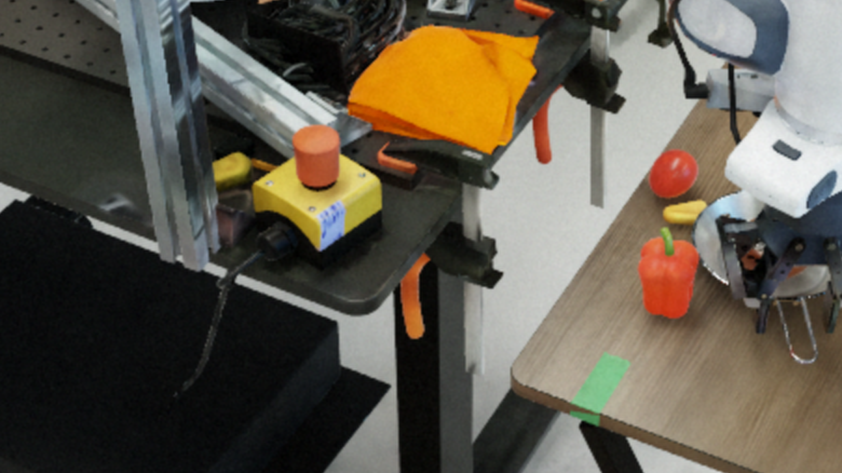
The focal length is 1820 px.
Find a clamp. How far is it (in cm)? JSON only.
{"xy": [464, 246], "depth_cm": 157.2}
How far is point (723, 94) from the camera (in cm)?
134.9
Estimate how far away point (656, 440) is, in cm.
135.3
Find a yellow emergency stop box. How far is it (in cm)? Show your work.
Pixel: (302, 196)
Opposite edges: (263, 249), (357, 163)
Size in pixels = √((357 - 263)² + (249 - 163)²) = 127 px
True size ≈ 10.4 cm
Depth = focal length × true size / size in pixels = 1820 × 10.4 / 127 = 149.0 cm
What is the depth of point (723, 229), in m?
1.35
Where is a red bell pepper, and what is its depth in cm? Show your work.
Pixel: (656, 265)
Opposite edges: (639, 267), (694, 277)
Size in pixels = √((694 - 639)² + (277 - 267)²) = 56 px
True size ≈ 4.4 cm
Depth = focal length × true size / size in pixels = 1820 × 4.4 / 56 = 143.0 cm
